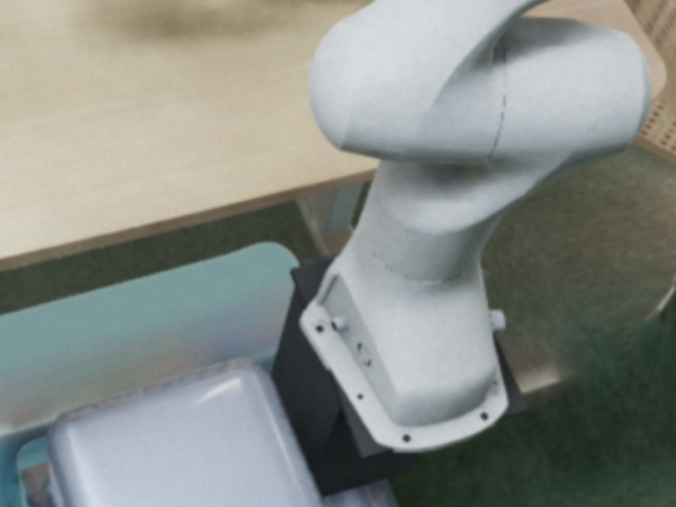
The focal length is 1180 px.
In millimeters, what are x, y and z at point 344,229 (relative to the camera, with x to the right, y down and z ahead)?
(11, -41, 2046)

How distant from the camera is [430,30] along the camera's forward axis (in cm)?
78.5

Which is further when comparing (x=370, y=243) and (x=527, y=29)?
(x=370, y=243)

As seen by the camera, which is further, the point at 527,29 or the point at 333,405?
the point at 333,405

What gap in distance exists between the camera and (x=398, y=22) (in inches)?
31.40

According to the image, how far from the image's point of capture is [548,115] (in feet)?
2.72

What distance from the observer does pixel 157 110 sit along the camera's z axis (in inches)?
48.32

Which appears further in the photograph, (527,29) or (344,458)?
(344,458)

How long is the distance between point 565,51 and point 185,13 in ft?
1.93

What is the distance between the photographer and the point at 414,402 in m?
1.04

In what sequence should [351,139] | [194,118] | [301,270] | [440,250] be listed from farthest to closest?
[194,118] > [301,270] > [440,250] > [351,139]

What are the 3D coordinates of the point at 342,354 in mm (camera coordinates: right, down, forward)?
(4, 95, 1104)

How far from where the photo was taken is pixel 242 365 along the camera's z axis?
1.06 m

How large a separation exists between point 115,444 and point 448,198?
353 millimetres

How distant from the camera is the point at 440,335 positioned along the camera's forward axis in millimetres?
1035

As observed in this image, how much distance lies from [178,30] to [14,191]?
26.9 centimetres

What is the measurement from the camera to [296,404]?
1302 mm

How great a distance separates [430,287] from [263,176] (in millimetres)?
270

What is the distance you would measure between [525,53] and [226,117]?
48.2cm

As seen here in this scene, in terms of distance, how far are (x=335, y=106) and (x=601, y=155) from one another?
207mm

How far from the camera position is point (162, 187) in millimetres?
1179

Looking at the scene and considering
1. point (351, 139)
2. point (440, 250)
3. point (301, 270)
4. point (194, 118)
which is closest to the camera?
point (351, 139)

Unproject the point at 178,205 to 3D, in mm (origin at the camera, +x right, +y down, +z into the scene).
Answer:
(-159, -48, 1172)
